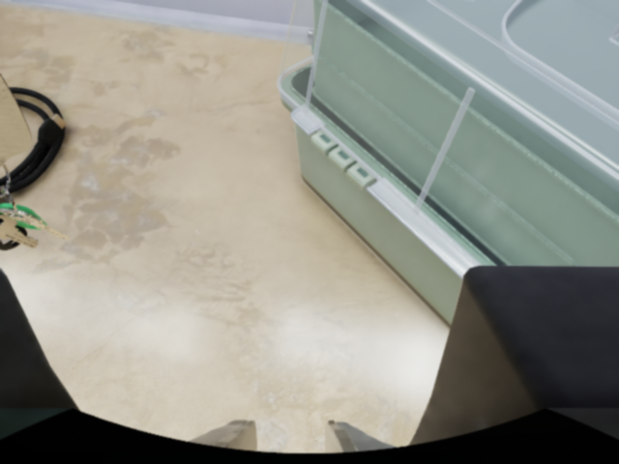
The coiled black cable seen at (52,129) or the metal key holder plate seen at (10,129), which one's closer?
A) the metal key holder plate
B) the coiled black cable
A) the metal key holder plate
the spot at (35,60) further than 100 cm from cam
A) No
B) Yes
A) No
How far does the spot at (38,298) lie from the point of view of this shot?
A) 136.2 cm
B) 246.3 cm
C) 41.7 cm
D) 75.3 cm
C) 41.7 cm
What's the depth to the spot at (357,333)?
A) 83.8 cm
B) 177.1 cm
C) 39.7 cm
C) 39.7 cm
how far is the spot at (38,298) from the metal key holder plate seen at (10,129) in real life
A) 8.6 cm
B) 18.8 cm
B) 18.8 cm
